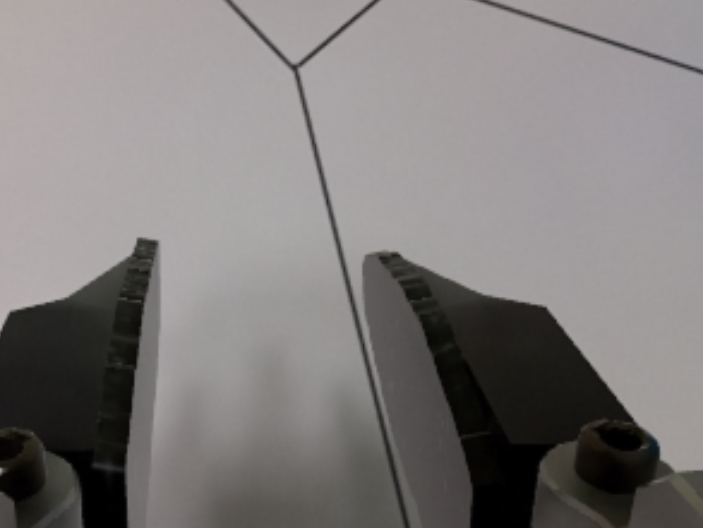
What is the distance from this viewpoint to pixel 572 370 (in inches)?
3.55

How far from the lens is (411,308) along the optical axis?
0.336 ft

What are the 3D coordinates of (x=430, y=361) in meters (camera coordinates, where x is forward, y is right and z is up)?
(0.094, 0.007, -0.009)

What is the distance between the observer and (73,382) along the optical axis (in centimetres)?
8.2

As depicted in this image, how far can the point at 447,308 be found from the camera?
0.102 m

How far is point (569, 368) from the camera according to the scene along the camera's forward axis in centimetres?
9.1

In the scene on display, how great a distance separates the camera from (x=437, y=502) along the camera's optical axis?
91 millimetres

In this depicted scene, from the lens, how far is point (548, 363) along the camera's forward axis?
91mm

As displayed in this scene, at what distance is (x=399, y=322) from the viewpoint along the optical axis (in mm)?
109

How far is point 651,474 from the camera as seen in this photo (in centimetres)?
7.0

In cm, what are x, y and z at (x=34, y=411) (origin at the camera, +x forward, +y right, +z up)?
(7.7, -2.6, -1.2)

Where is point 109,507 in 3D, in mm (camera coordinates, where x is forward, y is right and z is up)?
(74, -19, -19)
